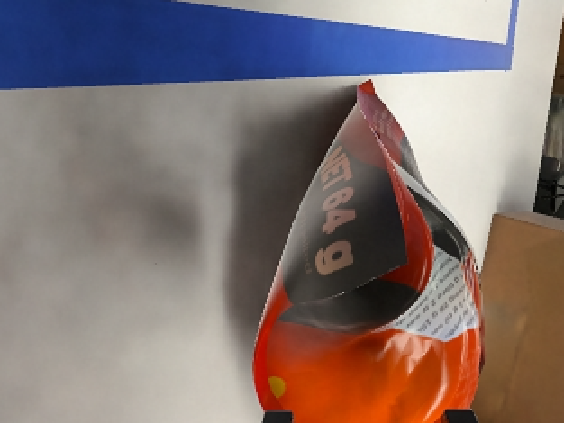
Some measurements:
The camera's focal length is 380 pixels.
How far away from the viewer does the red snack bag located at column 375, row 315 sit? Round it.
approximately 9 cm
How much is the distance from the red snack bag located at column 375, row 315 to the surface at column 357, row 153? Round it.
approximately 6 cm
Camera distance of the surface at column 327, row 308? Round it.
approximately 10 cm
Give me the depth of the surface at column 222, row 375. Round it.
approximately 17 cm
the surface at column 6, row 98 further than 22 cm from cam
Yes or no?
no
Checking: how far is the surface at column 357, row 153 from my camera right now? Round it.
approximately 13 cm
